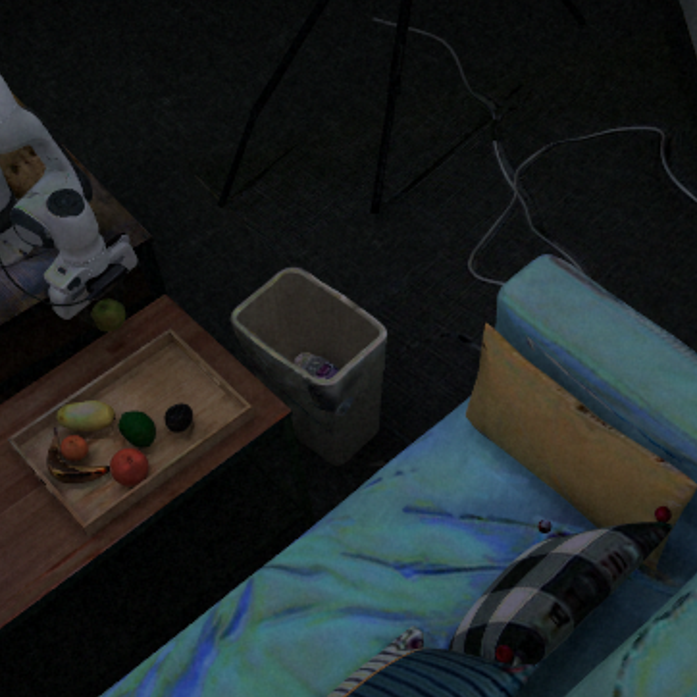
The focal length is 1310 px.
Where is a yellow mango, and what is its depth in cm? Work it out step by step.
Pixel: (76, 418)
Opposite edges: (57, 415), (115, 415)
Size in the image = 115 - 57 = 58 px
Actual size ≈ 11.7 cm
Depth = focal length * actual size / size in the image = 1310 * 11.7 / 58 = 264.3 cm
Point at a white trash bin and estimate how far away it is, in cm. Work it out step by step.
Pixel: (262, 322)
Opposite edges: (252, 294), (379, 421)
Size in the image = sqrt((379 - 252)^2 + (421 - 294)^2) = 180 px
Actual size ≈ 44.0 cm
Depth = focal length * actual size / size in the image = 1310 * 44.0 / 180 = 320.2 cm
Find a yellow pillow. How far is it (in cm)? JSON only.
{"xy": [520, 426], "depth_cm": 247.2}
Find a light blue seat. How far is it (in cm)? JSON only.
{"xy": [426, 516], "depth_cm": 252.8}
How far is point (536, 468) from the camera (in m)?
2.487
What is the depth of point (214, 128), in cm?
397.0
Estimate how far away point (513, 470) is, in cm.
258.4
